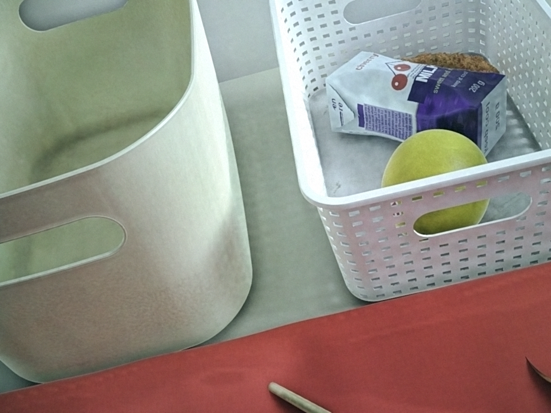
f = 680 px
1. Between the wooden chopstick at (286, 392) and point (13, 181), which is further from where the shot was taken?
point (13, 181)
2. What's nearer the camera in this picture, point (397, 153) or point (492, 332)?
point (492, 332)
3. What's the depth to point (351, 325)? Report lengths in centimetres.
33.6
